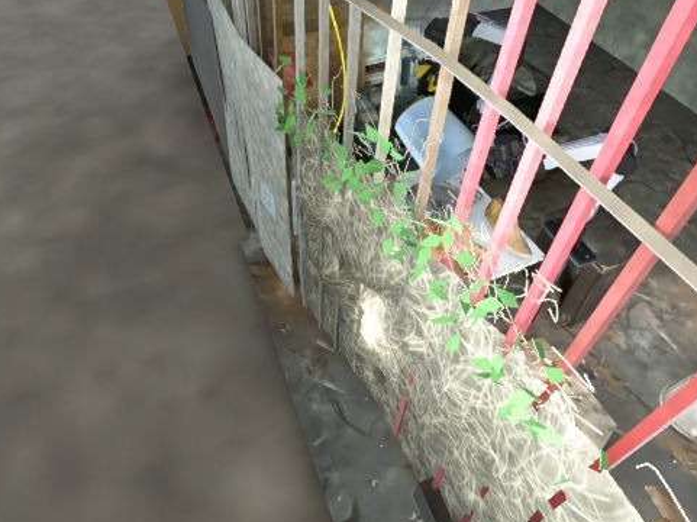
**Depth of pixel x=642, y=312 from the viewer? Report lengths in feet. Tell me briefly.**
Looking through the camera, pixel x=642, y=312 is about 8.2 feet away.

**What's farther from the viewpoint: pixel x=532, y=374 or pixel x=210, y=225? Use a full sentence.**
From the camera's viewpoint, the farther of pixel x=532, y=374 and pixel x=210, y=225 is pixel x=210, y=225.

**Please determine how far apart pixel x=642, y=312 and pixel x=210, y=225 are. Report lengths in feet. Tell me briefly.**
The distance from pixel x=642, y=312 to pixel x=210, y=225 is 7.2 feet.

**Tell me: pixel x=170, y=363 or pixel x=341, y=13, which is nearer the camera? Use a full sentence.**
In the depth comparison of pixel x=170, y=363 and pixel x=341, y=13, the closer one is pixel x=170, y=363.

**Guess how far pixel x=654, y=424 is from the lens. Report lengths in feet. Use a full sentence.**
From the look of it, pixel x=654, y=424 is 2.6 feet from the camera.

**Let me know the depth of pixel x=522, y=68. Report lengths in feet. Use a full sentence.**
The estimated depth of pixel x=522, y=68 from the camera is 9.5 feet.

**Distance, pixel x=532, y=374 to pixel x=341, y=13? Report lengths in feet. Tell me briefly.**
The Euclidean distance from pixel x=532, y=374 to pixel x=341, y=13 measures 7.7 feet.

**So how far is pixel x=654, y=424 from pixel x=522, y=68? Report lengths in feet. Tell me briefly.**
The 3D distance between pixel x=654, y=424 and pixel x=522, y=68 comes to 8.4 feet.

